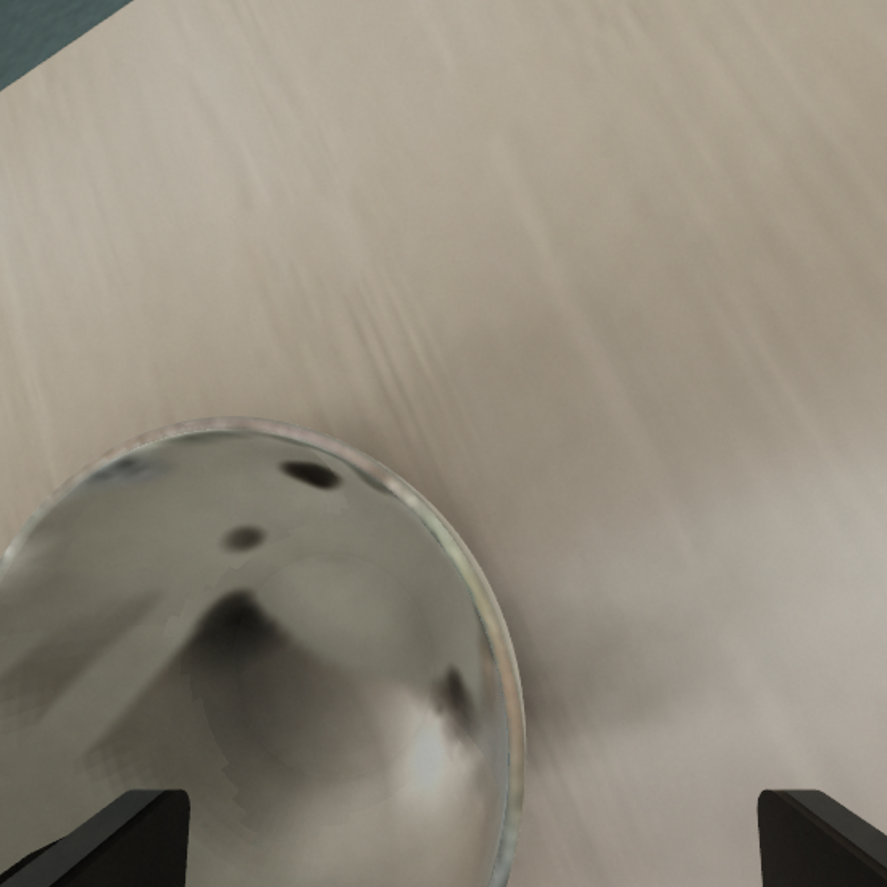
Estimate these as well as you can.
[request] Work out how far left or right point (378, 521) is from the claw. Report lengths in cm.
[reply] left by 2.3
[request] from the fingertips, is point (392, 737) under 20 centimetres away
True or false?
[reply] True
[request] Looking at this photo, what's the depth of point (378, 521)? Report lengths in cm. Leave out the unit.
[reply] 13.2
